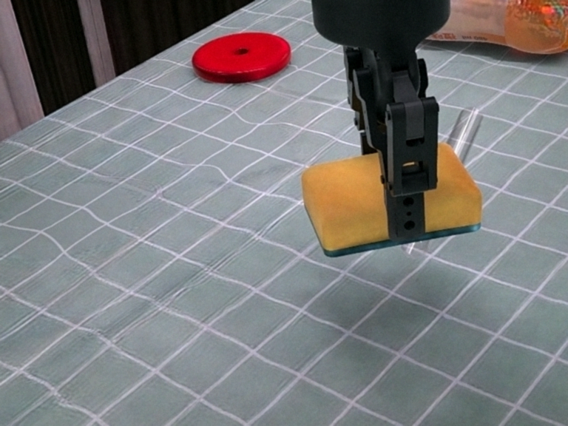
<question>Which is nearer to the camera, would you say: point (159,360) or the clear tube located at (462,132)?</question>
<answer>point (159,360)</answer>
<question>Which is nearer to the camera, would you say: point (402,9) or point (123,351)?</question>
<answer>point (402,9)</answer>
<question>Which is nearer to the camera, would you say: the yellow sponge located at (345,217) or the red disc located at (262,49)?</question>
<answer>yellow sponge</answer>
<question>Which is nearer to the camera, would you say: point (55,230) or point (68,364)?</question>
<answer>point (68,364)</answer>
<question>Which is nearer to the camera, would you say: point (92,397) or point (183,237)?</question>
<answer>point (92,397)</answer>
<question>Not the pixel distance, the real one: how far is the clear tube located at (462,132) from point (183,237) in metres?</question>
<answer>0.233</answer>
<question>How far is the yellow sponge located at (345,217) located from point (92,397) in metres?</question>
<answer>0.186</answer>
